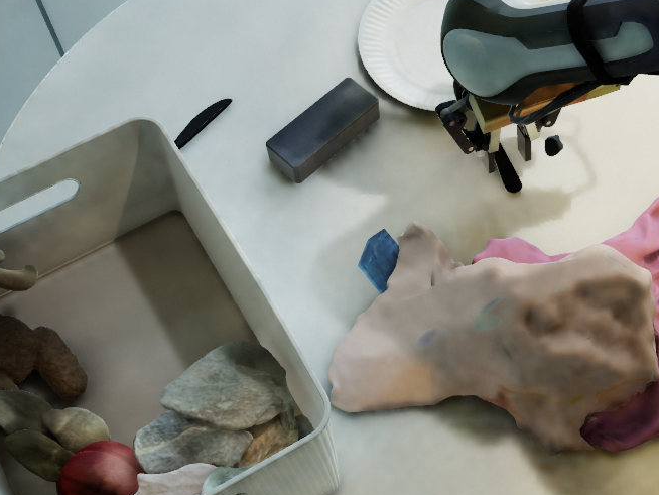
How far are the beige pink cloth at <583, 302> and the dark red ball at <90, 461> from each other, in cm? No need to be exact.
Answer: roughly 47 cm
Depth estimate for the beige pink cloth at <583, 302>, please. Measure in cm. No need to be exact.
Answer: roughly 110 cm
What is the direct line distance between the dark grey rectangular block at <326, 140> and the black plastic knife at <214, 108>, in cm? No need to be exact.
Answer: roughly 15 cm
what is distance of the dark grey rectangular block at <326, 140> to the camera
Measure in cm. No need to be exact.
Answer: roughly 130 cm
